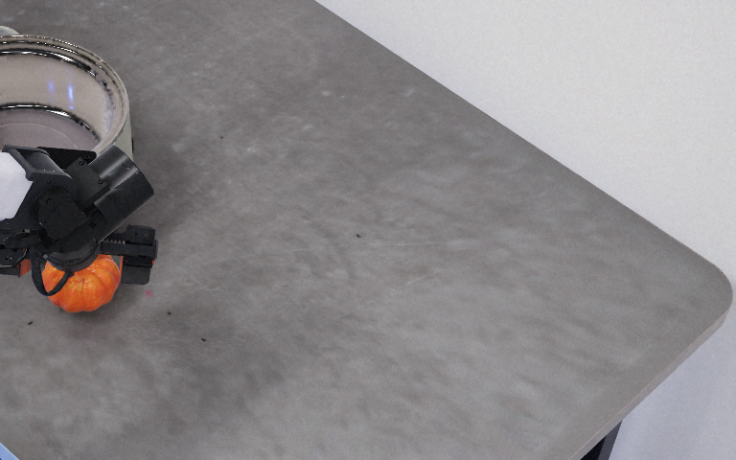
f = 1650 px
farther from camera: the surface at [21, 7] or the surface at [719, 58]?
A: the surface at [21, 7] B: the surface at [719, 58]
A: the surface at [21, 7]
how about the surface at [340, 57], is it farther than 4.1 feet from the camera
A: No B: Yes
B: Yes
What's the length of the vector from the surface at [2, 276] to the surface at [719, 58]?
A: 26.5 feet B: 5.7 feet C: 2.7 feet D: 12.3 feet
C: 2.7 feet
For the surface at [419, 82] and the surface at [478, 358], whose distance to the camera is larger?
A: the surface at [419, 82] B: the surface at [478, 358]
A: the surface at [419, 82]
The surface at [2, 276] is less than 10 feet from camera, true?
A: Yes B: No
A: Yes
